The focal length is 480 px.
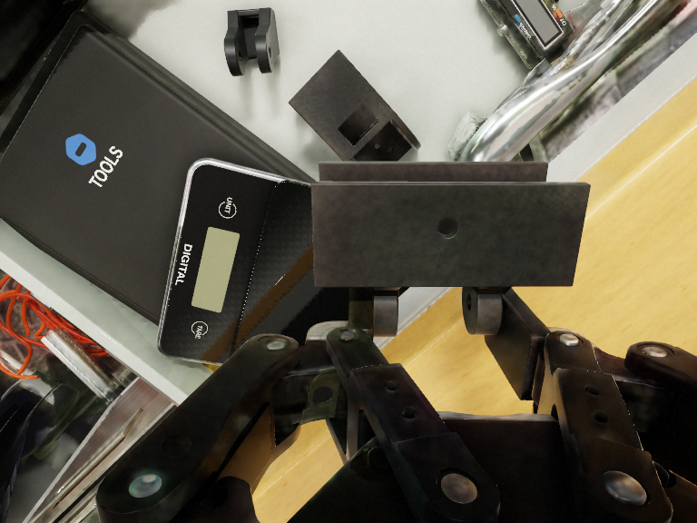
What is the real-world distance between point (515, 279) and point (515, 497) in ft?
0.242

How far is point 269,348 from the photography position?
0.116 meters

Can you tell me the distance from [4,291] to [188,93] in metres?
1.200

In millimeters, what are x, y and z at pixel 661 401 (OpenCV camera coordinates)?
(76, 34, 116)

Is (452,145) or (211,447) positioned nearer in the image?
(211,447)

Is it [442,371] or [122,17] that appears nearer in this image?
[442,371]

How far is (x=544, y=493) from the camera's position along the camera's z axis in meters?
0.079

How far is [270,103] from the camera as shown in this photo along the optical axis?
1.091 ft

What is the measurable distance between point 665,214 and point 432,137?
169 mm

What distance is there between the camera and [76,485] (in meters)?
0.614

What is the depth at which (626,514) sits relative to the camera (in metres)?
0.067

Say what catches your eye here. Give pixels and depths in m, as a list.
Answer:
- shiny silver utensil (530, 118): 0.303 m

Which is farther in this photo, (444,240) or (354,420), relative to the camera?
(444,240)

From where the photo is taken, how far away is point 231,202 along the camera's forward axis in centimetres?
31.4

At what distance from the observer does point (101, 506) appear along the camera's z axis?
0.072 meters

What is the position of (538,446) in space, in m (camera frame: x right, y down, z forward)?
(0.036, 0.035, 0.090)

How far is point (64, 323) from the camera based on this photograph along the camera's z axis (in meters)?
1.187

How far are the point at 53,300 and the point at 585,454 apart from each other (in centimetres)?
34.0
